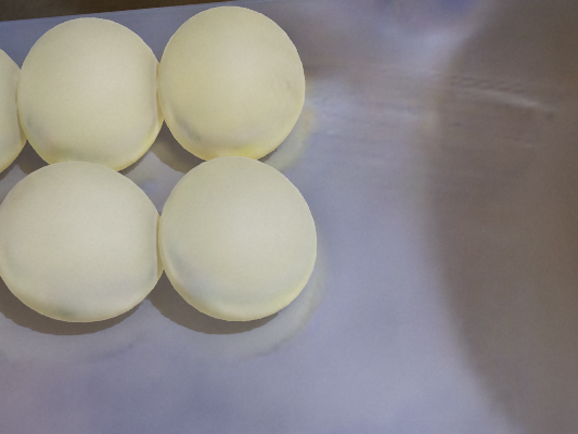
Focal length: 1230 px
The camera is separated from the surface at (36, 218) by 0.315 m.
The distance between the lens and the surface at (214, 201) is 0.314 m.
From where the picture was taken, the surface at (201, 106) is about 0.334 m away.
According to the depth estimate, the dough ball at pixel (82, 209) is 0.316 m from the camera.
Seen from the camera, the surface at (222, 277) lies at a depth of 0.312 m.
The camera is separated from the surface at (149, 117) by 0.345 m.
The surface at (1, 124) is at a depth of 0.342 m.
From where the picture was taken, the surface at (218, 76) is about 0.332 m away.
